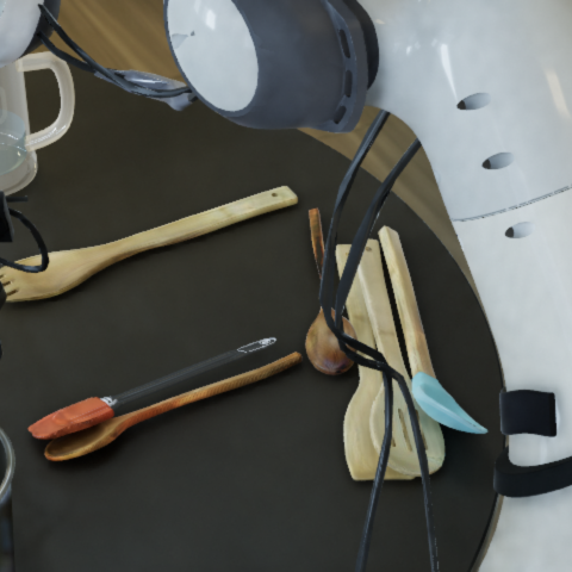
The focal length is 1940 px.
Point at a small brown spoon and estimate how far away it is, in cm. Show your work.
Pixel: (78, 447)
Opposite edges: (45, 455), (299, 363)
Apparent span = sqrt((299 - 45)**2 + (455 - 363)**2) = 270 px
True span ~ 22.4 cm
Distance = focal length * true span / apparent span = 1940 * 22.4 / 270 = 160.9 cm
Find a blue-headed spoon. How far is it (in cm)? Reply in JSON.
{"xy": [396, 265], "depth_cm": 169.7}
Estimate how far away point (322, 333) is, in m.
1.62
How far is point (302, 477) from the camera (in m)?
1.51
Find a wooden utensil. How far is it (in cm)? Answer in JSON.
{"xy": [72, 269], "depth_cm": 169.4}
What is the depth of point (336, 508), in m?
1.48
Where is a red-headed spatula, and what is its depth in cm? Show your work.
Pixel: (87, 415)
Opposite edges: (32, 434), (275, 343)
Apparent span = sqrt((275 - 32)**2 + (434 - 343)**2) = 259 px
True span ~ 21.9 cm
Distance = focal length * true span / apparent span = 1940 * 21.9 / 259 = 164.0 cm
